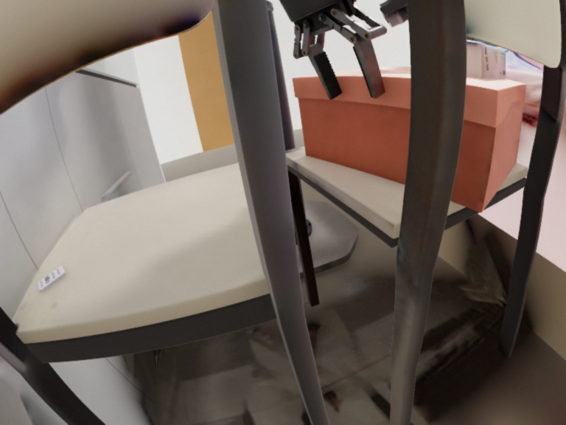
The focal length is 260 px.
**Under 0.08 meters from the camera, the salmon shoe box lid seen at (480, 95)?
A: Yes B: No**
B

**The spot at (323, 100) farther than the small white desiccant sachet seen at (51, 277) by?
A: 0.23 meters B: 0.14 meters**
B

**please estimate depth for the spot at (495, 48)
A: 0.38 meters B: 0.24 meters C: 0.15 meters**
B

**For my depth test, please say which of the spot at (375, 150) and the spot at (483, 167) is the farther object.
A: the spot at (375, 150) B: the spot at (483, 167)**
A

